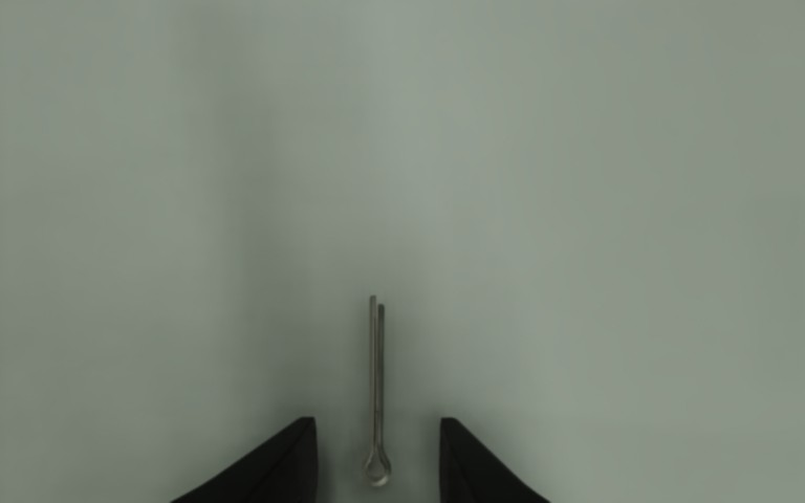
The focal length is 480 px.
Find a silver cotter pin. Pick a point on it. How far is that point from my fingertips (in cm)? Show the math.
Where the fingertips would meet: at (378, 444), depth ≈ 9.3 cm
Silver cotter pin: at (375, 429), depth ≈ 10.3 cm
Ahead = object depth − fingertip depth = 10.3 − 9.3 = 1.0 cm
Right of the fingertips ≈ -0.1 cm
Down from the fingertips ≈ 0.0 cm
Distance = √(ahead² + right² + down²) = √(1.0² + (-0.1)² + 0.0²) = 1.0 cm
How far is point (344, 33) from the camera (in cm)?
12.1
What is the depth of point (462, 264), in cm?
11.0
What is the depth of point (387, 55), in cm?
12.0
